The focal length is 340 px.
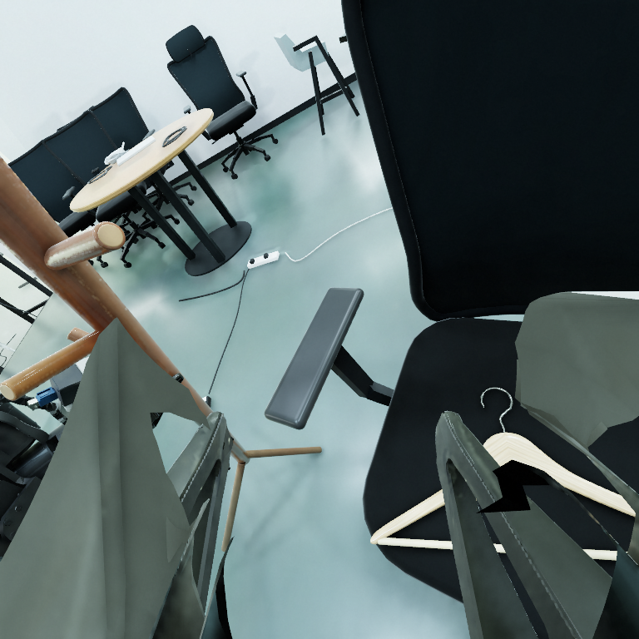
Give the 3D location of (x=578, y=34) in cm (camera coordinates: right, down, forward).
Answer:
(30.4, -33.4, 39.3)

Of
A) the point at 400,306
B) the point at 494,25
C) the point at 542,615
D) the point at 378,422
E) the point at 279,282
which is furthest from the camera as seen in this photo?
the point at 279,282

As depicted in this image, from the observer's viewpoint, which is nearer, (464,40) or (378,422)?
(464,40)

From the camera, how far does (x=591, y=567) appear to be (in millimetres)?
67

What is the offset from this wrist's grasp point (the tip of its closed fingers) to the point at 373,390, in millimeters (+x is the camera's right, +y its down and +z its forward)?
(104, 107, 554)

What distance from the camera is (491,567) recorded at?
97mm

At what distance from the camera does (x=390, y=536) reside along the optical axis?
0.539 meters

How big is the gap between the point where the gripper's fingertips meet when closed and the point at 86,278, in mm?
266

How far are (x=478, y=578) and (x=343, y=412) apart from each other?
1154mm

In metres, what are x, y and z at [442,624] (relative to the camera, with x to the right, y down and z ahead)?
(0.281, 0.699, 0.769)

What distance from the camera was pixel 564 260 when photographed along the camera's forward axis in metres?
0.554

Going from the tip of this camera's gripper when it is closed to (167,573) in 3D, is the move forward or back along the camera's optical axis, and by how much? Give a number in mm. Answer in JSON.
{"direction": "back", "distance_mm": 98}

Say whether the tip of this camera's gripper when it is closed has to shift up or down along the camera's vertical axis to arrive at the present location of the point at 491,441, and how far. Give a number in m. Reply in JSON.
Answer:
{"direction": "down", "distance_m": 0.160}

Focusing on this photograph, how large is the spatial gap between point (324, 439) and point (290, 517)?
261 mm

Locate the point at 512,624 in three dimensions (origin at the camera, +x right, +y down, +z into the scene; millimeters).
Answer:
(53, 83, 91)

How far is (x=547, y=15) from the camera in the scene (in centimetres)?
39.7

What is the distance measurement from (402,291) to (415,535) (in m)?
1.072

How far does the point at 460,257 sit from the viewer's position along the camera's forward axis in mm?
619

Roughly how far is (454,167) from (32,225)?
533 millimetres

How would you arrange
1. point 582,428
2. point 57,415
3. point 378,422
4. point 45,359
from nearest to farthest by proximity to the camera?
point 582,428, point 45,359, point 57,415, point 378,422

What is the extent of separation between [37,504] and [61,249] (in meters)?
0.269

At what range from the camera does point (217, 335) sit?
72.31 inches

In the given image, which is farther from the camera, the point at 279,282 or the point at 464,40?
the point at 279,282

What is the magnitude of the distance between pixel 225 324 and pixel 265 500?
3.293 feet

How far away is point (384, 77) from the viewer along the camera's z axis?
48.8cm

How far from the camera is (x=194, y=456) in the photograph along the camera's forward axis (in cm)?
9.4

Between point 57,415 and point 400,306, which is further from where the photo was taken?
point 400,306
